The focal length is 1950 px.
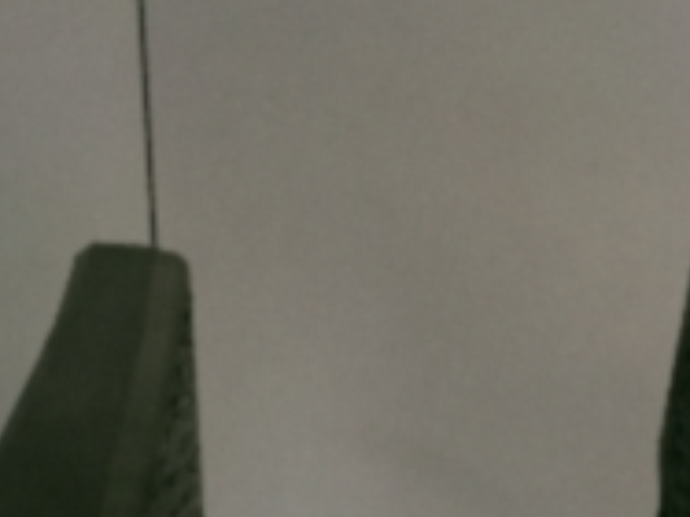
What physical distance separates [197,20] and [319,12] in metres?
0.085

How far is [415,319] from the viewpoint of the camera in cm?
68.3

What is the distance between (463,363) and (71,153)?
10.96 inches

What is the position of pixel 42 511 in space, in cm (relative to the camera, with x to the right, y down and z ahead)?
(-1.4, 1.2, 9.3)

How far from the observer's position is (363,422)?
28.47 inches

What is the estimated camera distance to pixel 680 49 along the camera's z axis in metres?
0.549

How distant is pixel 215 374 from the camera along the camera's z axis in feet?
2.651

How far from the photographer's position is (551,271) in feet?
2.020

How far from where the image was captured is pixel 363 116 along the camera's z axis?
684 millimetres

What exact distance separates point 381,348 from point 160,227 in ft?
0.513

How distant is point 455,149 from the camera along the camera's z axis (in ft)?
2.113

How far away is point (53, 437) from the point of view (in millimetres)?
97

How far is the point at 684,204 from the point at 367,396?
7.59 inches

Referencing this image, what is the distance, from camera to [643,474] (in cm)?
59.9

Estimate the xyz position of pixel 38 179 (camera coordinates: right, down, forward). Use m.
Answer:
(-0.142, -0.037, 0.907)

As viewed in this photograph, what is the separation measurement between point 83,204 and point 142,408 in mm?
786

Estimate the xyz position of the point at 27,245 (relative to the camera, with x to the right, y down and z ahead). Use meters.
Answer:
(-0.151, -0.006, 0.931)
